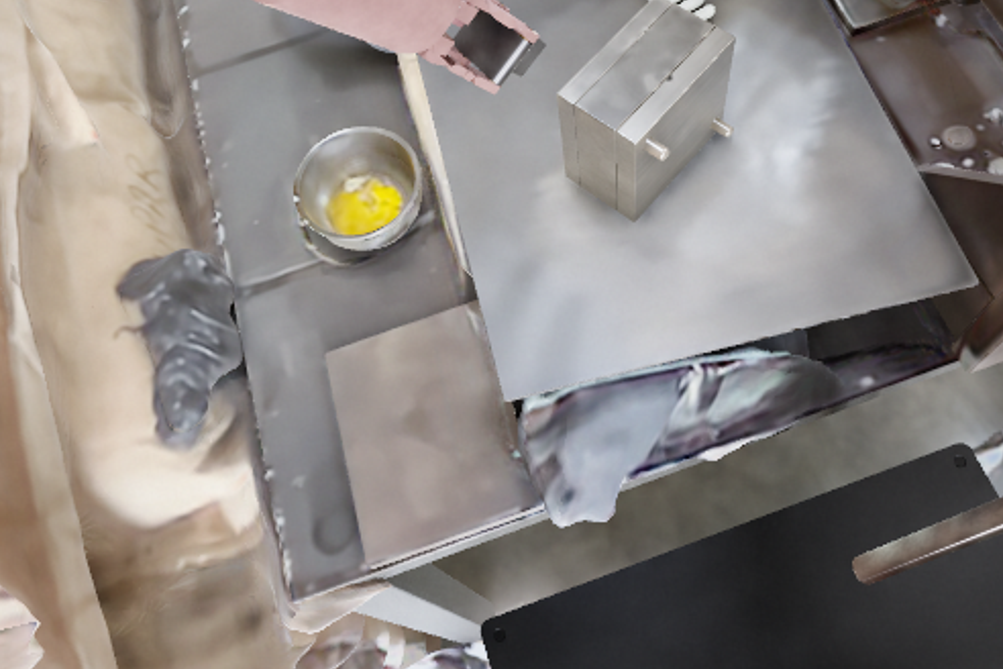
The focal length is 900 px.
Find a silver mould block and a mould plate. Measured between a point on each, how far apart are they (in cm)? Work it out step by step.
Silver mould block: at (641, 54), depth ≈ 53.6 cm
Mould plate: at (679, 127), depth ≈ 54.9 cm
Difference in the image plane ≈ 4.9 cm
Depth difference = 54.9 - 53.6 = 1.3 cm
Total distance = sqrt(difference in the image plane^2 + depth difference^2) = sqrt(4.9^2 + 1.3^2) = 5.1 cm
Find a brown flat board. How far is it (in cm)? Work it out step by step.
Pixel: (457, 476)
Edge pixels: (388, 330), (457, 537)
Size in pixels = sqrt((457 - 388)^2 + (537 - 330)^2) = 218 px
True size ≈ 15.7 cm
Distance = focal length * true size / size in pixels = 900 * 15.7 / 218 = 64.8 cm
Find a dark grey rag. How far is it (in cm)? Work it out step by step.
Pixel: (190, 319)
Edge pixels: (163, 258), (214, 385)
Size in pixels = sqrt((214 - 163)^2 + (385 - 258)^2) = 137 px
True size ≈ 10.2 cm
Distance = focal length * true size / size in pixels = 900 * 10.2 / 137 = 67.0 cm
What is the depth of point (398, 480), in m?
0.61
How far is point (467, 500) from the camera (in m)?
0.60
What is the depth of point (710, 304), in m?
0.56
